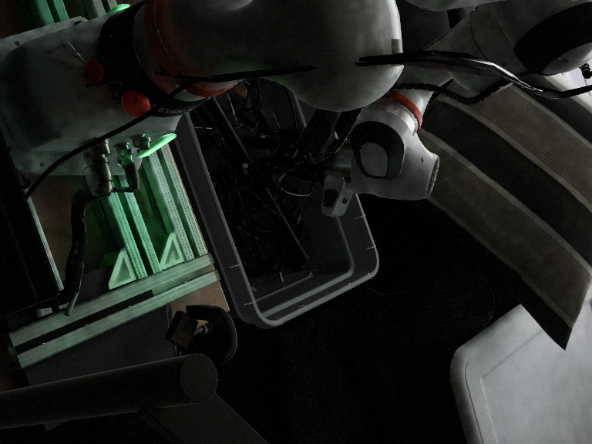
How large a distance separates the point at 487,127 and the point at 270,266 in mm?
476

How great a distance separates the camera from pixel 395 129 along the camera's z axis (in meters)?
1.166

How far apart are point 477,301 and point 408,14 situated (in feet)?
1.851

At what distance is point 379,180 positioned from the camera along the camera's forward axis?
4.089 feet

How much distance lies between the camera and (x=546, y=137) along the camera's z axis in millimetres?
1330

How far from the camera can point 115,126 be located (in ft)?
2.594

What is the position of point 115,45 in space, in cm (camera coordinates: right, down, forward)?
(-17.6, -17.1, 75.5)

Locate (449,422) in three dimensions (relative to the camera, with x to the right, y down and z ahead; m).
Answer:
(0.264, 0.344, 1.333)

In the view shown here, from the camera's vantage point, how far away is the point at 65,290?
77.7cm

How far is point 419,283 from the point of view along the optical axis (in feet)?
5.144

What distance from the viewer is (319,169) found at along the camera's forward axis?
1.288m

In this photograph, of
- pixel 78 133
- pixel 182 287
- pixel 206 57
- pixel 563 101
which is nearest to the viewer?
pixel 206 57

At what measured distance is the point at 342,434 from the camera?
4.533 feet

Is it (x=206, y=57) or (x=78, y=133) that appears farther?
(x=78, y=133)

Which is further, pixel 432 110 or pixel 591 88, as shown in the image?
pixel 432 110

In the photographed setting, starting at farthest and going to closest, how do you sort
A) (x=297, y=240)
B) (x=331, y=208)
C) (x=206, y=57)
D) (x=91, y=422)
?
(x=297, y=240)
(x=331, y=208)
(x=91, y=422)
(x=206, y=57)

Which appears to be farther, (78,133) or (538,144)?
(538,144)

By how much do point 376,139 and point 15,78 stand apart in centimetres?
56.7

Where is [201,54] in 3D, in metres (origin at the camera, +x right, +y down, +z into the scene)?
(-0.086, -0.153, 0.711)

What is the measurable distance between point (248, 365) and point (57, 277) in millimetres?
679

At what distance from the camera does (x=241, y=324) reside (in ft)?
4.748

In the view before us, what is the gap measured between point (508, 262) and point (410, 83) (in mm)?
370

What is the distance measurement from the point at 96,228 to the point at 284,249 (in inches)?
26.81
